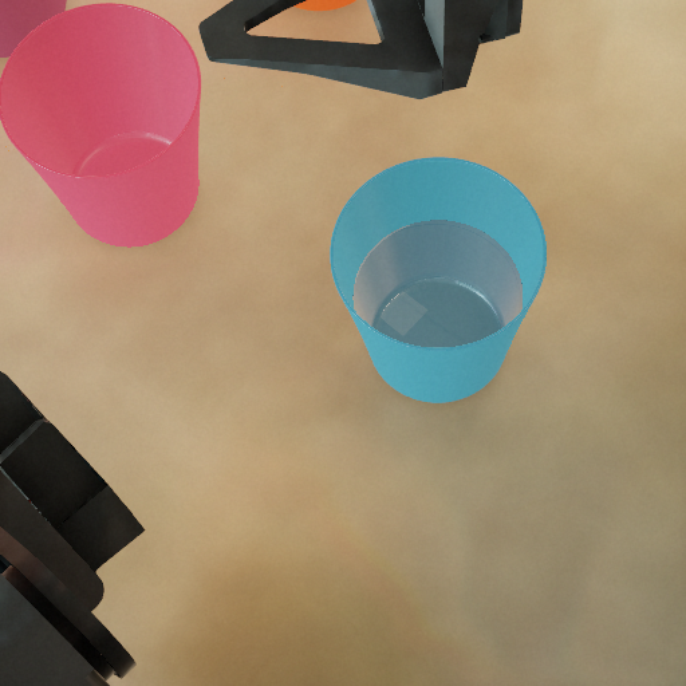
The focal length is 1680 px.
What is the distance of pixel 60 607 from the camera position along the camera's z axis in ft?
1.233

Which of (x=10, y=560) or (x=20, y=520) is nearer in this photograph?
(x=10, y=560)

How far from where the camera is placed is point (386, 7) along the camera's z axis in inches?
22.52

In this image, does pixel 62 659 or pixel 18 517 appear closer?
pixel 62 659

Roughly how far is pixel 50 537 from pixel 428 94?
206 mm

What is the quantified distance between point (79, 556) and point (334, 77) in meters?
0.191

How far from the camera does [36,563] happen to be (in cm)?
38.1

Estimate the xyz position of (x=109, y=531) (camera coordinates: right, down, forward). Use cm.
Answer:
(-6.9, 5.6, 49.8)

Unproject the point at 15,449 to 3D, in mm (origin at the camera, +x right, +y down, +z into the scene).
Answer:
(-96, 31, 491)

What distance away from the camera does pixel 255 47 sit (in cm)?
56.5

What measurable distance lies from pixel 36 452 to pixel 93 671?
13.9 centimetres

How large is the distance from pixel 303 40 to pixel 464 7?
61 millimetres

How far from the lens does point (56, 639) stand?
365 mm

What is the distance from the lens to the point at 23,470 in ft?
1.617

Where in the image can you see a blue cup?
(452, 235)

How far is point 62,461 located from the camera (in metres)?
0.497

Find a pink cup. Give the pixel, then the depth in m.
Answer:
(78, 90), 0.698 m

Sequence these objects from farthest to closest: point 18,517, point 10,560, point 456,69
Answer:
1. point 456,69
2. point 18,517
3. point 10,560

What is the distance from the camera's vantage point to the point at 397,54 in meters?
0.565
